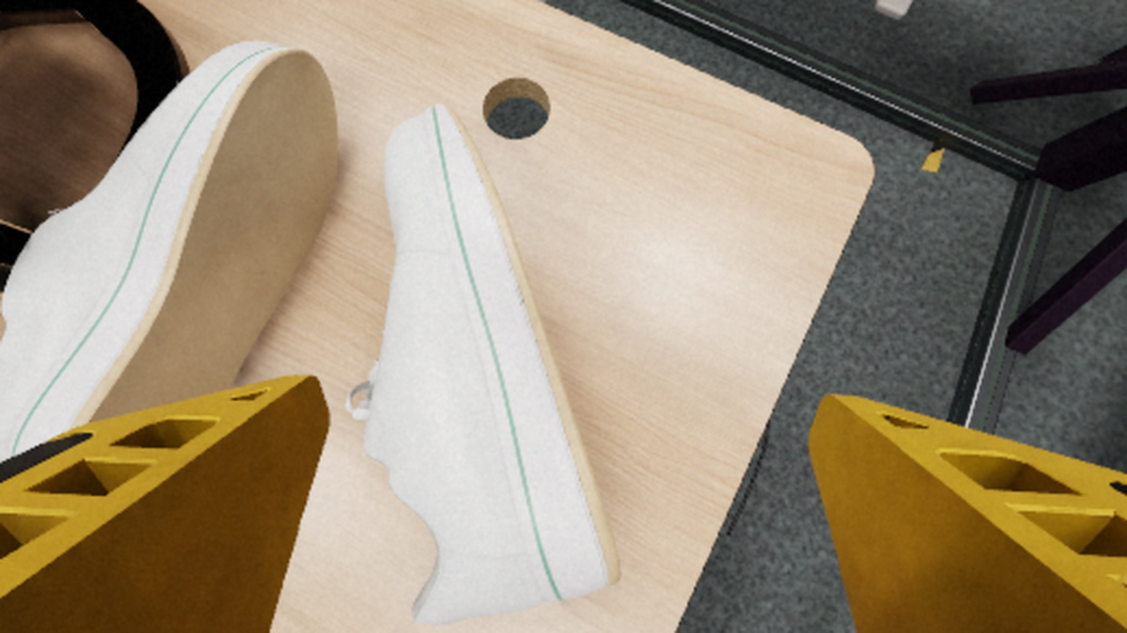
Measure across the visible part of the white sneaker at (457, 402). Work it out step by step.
Real size ~ 23.0 cm
Endpoints: (382, 168), (524, 610)
Size in the image = sqrt((524 - 382)**2 + (610 - 168)**2) = 464 px
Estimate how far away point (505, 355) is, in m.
0.226
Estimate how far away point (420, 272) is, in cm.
23.3
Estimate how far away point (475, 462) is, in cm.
21.9
